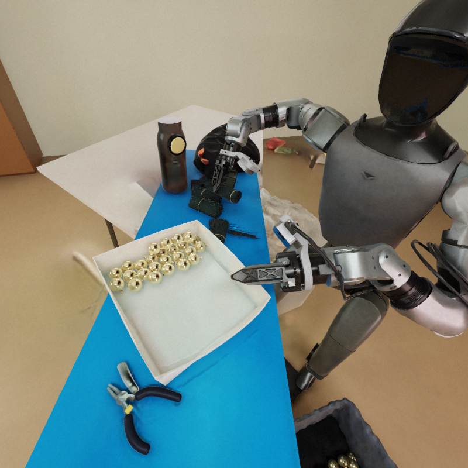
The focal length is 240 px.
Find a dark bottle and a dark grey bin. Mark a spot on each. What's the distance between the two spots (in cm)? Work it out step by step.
Dark bottle: pixel (174, 133), depth ≈ 77.0 cm
Dark grey bin: pixel (351, 429), depth ≈ 78.4 cm
Gap across the image ≈ 112.4 cm
Depth gap = 78.4 - 77.0 = 1.4 cm
Total distance = sqrt(gap across the image^2 + depth gap^2) = sqrt(112.4^2 + 1.4^2) = 112.4 cm
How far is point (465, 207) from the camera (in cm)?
34.9
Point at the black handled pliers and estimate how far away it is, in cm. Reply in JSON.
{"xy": [121, 399], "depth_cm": 38.6}
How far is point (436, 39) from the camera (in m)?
0.264
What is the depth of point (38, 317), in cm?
127.7
